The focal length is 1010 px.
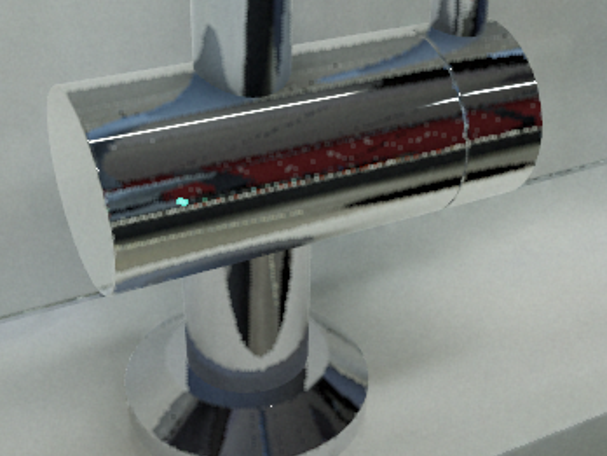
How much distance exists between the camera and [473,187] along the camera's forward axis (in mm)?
206

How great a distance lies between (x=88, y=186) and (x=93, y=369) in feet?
0.256

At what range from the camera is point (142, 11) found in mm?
228

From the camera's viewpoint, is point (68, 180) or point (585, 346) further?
point (585, 346)

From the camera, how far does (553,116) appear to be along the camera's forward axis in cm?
30.5

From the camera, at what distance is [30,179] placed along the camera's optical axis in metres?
0.238

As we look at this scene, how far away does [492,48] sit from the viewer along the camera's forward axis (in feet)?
0.666

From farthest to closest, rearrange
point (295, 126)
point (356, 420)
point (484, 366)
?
point (484, 366), point (356, 420), point (295, 126)

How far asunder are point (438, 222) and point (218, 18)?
0.139 metres

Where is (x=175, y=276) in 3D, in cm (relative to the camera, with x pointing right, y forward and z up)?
(-2.4, 18.8, -0.9)

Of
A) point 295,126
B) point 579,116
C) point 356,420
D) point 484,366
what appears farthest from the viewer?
point 579,116

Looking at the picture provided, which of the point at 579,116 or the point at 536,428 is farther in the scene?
the point at 579,116

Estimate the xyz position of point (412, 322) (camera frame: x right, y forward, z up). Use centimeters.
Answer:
(2.8, 26.0, -2.4)

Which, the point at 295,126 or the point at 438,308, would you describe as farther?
the point at 438,308

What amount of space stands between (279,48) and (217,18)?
0.013 metres

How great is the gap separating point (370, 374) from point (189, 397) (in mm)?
49

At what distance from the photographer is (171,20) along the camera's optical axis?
0.232 m

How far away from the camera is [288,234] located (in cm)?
19.0

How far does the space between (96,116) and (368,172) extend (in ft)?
0.167

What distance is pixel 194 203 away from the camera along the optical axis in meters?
0.176

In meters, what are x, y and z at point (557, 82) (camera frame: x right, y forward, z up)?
(0.076, 0.298, 0.043)

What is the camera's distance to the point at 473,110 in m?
0.197
